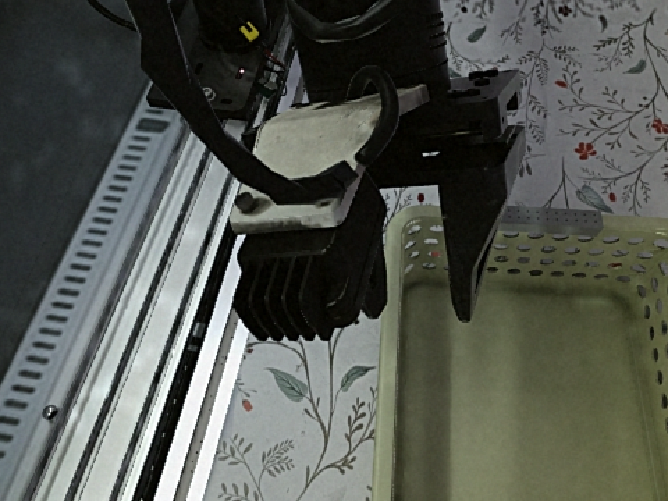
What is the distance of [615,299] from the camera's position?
40.6 centimetres

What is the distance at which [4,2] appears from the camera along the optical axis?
600 millimetres

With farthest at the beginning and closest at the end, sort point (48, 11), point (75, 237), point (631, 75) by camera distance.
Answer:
point (48, 11) → point (631, 75) → point (75, 237)

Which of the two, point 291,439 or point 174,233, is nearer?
point 291,439

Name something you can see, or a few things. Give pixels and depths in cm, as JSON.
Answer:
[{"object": "green plastic basket", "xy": [521, 405], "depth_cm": 37.2}]

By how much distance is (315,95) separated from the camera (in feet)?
0.675

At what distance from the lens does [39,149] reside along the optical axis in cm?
49.8

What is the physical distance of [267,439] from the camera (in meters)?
0.372

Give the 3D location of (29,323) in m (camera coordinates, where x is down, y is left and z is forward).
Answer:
(0.055, 0.231, 0.416)

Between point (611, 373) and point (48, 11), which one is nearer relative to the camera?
point (611, 373)

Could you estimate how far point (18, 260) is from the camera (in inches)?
17.46

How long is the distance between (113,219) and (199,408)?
0.588 ft

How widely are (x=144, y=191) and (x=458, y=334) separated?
0.287 m

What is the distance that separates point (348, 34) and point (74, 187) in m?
0.396

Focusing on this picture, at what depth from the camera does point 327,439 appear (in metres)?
0.371

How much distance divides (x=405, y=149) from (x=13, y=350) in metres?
0.357

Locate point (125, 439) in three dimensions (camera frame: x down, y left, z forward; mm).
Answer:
(129, 142, 375)

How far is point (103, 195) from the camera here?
46.9 cm
